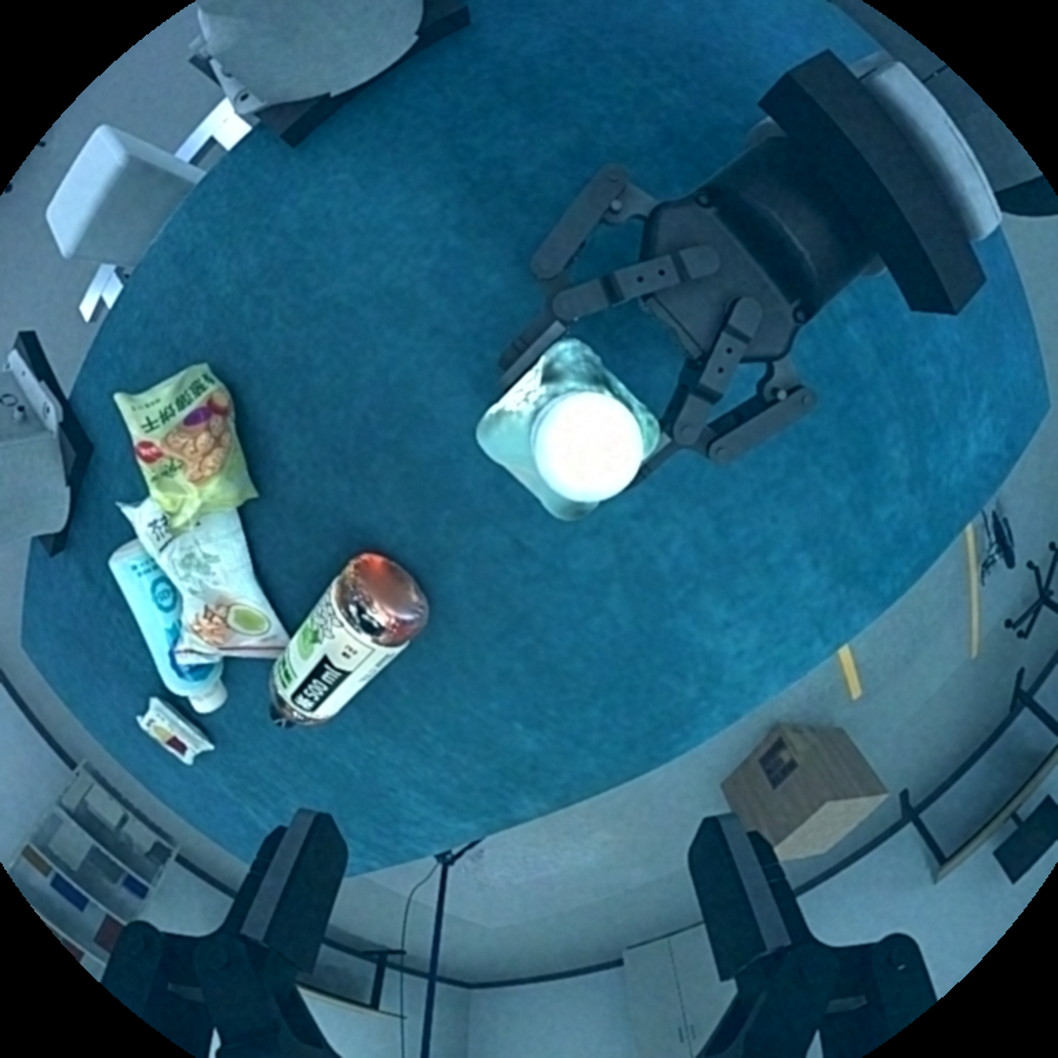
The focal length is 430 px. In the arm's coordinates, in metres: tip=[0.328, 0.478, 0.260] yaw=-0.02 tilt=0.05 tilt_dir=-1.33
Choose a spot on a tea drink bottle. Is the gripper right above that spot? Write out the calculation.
Tea drink bottle: at (365, 588)
Spot straight below the gripper: (519, 521)
Gap right in the picture: about -0.097 m
Gap up in the picture: about -0.024 m
Picture right, in the arm's axes = (cos(yaw), sin(yaw)) = (cos(-0.02), sin(-0.02)) = (1.000, -0.020)
Picture up, in the arm's axes = (-sin(yaw), cos(yaw)) = (0.020, 1.000)
Move = gap right * picture right + gap up * picture up = -0.097 * (1.000, -0.020) + (-0.024) * (0.020, 1.000) = (-0.097, -0.022) m
Target = tip + move = (0.328, 0.478) + (-0.097, -0.022) = (0.231, 0.456) m
Length of the move = sqrt((-0.097)^2 + (-0.022)^2) = 0.099 m
Lined up (within 0.02 m)? 0.099 >= 0.02, so no
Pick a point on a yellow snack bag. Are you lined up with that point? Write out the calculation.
Yellow snack bag: at (188, 456)
Spot straight below the gripper: (519, 521)
Gap right in the picture: about -0.212 m
Gap up in the picture: about 0.069 m
Picture right, in the arm's axes = (cos(yaw), sin(yaw)) = (cos(-0.02), sin(-0.02)) = (1.000, -0.020)
Picture up, in the arm's axes = (-sin(yaw), cos(yaw)) = (0.020, 1.000)
Move = gap right * picture right + gap up * picture up = -0.212 * (1.000, -0.020) + 0.069 * (0.020, 1.000) = (-0.211, 0.073) m
Target = tip + move = (0.328, 0.478) + (-0.211, 0.073) = (0.117, 0.551) m
Length of the move = sqrt((-0.211)^2 + 0.073^2) = 0.223 m
Lined up (within 0.02 m)? 0.223 >= 0.02, so no
